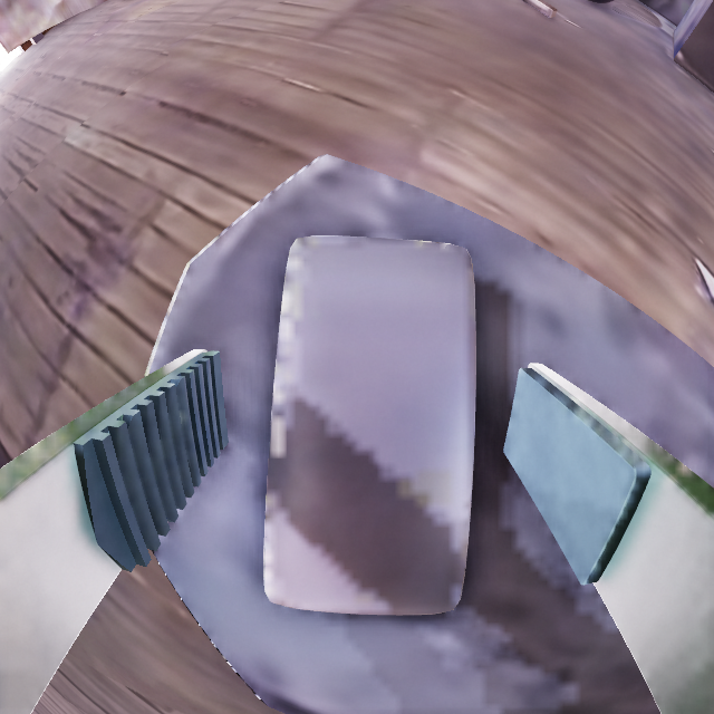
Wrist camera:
Question: Looking at this photo, what's the depth of the rounded rectangular block near 402,377? Round it.
Answer: about 4 in

Question: Give the 3D distance separating the rounded rectangular block near 402,377 and the surface at 221,671. Round it.
Answer: about 9 in

Question: the depth at the surface at 426,569? Round it.
Answer: about 3 in

Question: Is the surface at 221,671 nearer to the point the photo was taken from than the surface at 457,650?
Answer: nope

Question: Can you see whether the surface at 112,160 or the surface at 184,347 is farther from the camera?
Answer: the surface at 112,160

Question: I need the actual distance from the surface at 112,160 to the surface at 184,347, not the on-screen one. Round it.
Answer: about 11 in

